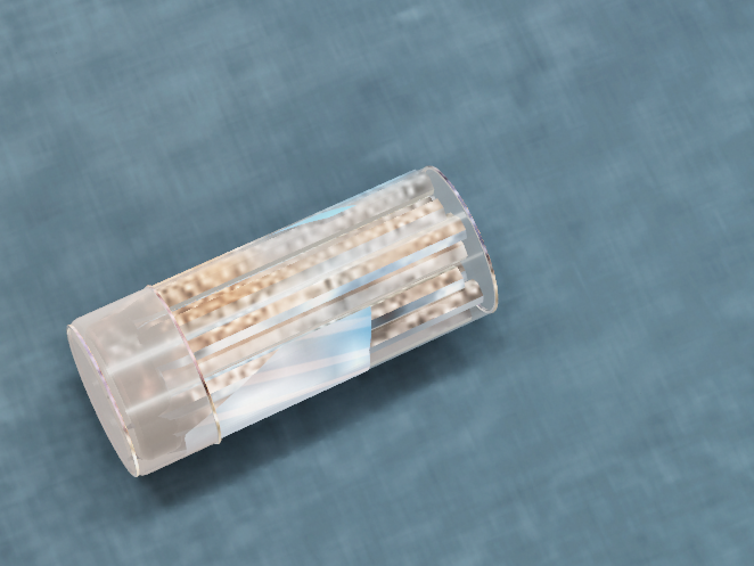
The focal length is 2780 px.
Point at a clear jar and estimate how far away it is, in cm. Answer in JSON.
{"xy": [313, 331], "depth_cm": 78.2}
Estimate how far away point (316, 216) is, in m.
0.803
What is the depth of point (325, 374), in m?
0.790
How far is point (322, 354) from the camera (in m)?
0.785
